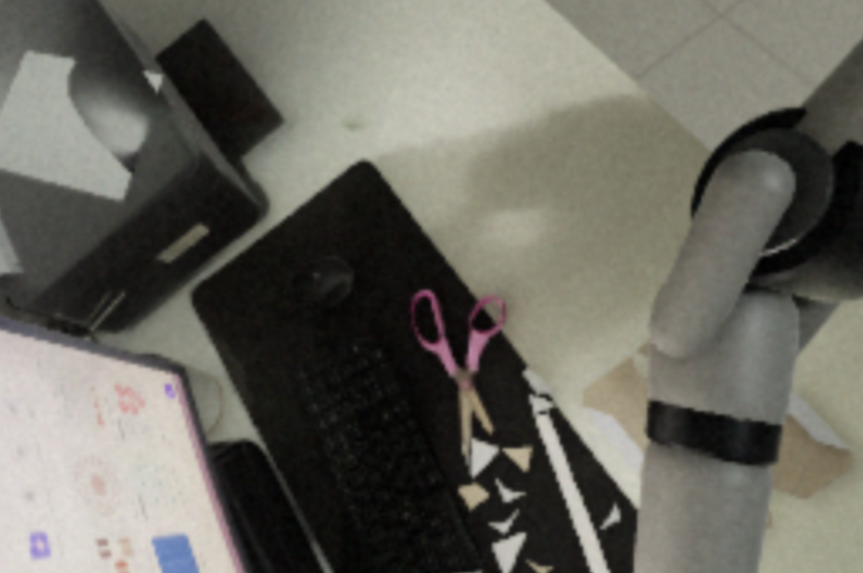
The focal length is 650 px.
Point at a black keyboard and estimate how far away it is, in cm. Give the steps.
Position in the image: (392, 503)
Edge pixels: (364, 549), (461, 507)
Apparent size = sqrt((461 - 364)**2 + (549 - 507)**2) = 106 px
Physical size ~ 10.3 cm
Distance from the camera = focal length * physical size / apparent size = 650 * 10.3 / 106 = 63.2 cm
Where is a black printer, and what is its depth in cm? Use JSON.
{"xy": [146, 133], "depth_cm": 68.9}
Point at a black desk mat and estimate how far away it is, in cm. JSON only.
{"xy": [244, 325], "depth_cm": 76.8}
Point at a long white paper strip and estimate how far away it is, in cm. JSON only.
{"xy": [547, 426], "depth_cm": 64.1}
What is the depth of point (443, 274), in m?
0.72
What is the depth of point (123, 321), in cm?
79.9
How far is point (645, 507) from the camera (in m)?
0.35
